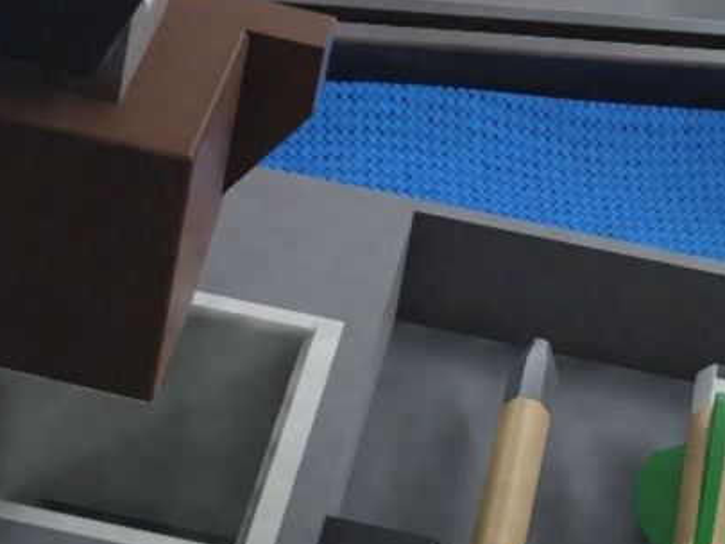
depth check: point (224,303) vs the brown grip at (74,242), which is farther point (224,303)
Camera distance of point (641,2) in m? 0.670
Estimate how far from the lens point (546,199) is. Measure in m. 0.585
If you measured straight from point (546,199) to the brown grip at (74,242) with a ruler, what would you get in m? 0.198
